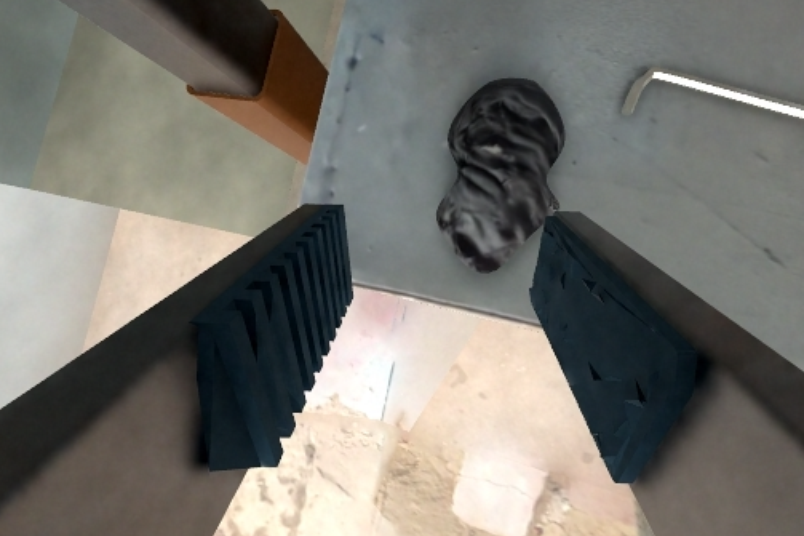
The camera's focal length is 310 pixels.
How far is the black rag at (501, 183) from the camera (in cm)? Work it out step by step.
Actual span ≈ 13.1 cm
Edges: (488, 273), (517, 78)
Span in pixels = √((517 - 488)² + (273 - 78)²) = 197 px
Distance from the camera = focal length · actual span / span in pixels = 310 · 13.1 / 197 = 20.6 cm
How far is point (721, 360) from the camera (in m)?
0.028
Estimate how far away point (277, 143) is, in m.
0.609
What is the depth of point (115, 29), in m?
0.343
